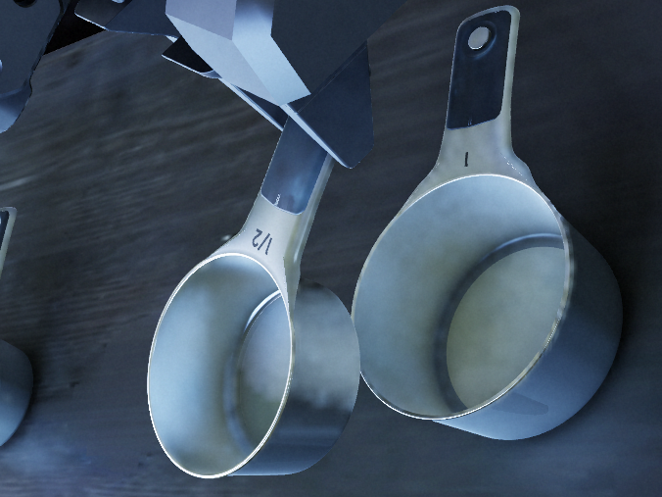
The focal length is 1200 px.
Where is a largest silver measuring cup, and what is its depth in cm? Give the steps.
Pixel: (492, 277)
Opposite edges: (412, 192), (612, 272)
Span in the image = √((612 − 412)² + (272 − 192)²) = 215 px
Real span ≈ 7.4 cm
Depth = focal length × real span ÷ span in the image = 1200 × 7.4 ÷ 215 = 41.3 cm
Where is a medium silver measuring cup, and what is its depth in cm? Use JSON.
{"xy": [216, 389], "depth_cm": 42.5}
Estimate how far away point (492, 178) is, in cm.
40.5
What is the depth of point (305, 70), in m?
0.248
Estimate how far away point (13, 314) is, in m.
0.659
